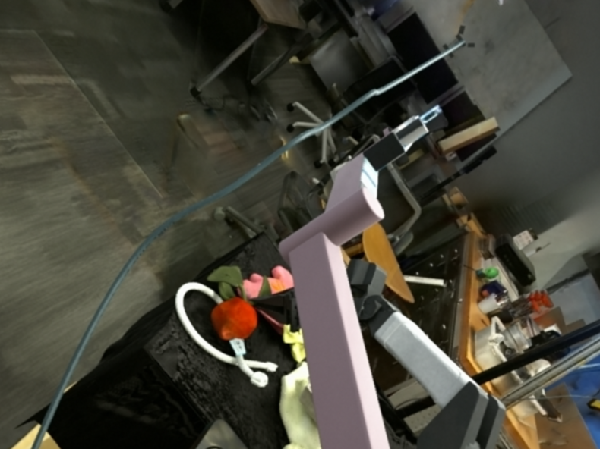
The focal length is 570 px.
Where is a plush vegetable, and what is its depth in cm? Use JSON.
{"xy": [243, 320], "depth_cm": 99.3}
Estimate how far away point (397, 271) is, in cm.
252.7
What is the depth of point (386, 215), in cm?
257.2
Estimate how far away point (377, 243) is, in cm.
249.5
